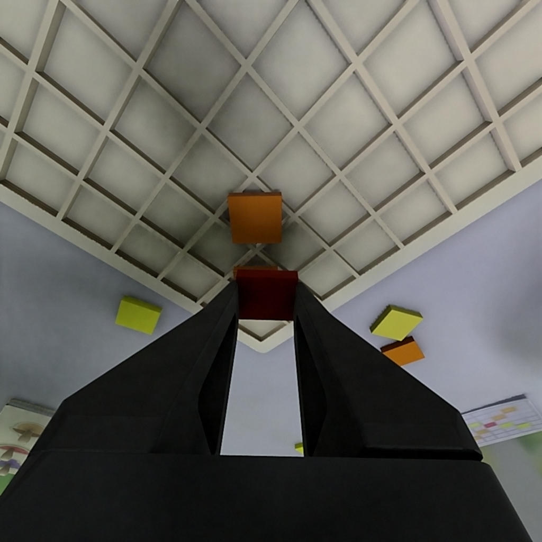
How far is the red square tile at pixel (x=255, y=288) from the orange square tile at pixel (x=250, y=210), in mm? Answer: About 40 millimetres.
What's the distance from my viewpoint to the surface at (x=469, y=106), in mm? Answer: I'd say 109 millimetres.
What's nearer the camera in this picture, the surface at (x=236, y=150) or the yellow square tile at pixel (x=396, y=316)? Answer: Pretty sure it's the surface at (x=236, y=150).
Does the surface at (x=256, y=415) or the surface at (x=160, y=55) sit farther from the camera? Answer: I'd go with the surface at (x=256, y=415).
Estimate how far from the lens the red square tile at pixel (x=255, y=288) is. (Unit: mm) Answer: Close to 110 millimetres.
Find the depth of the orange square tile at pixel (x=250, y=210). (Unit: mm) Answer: About 126 millimetres.
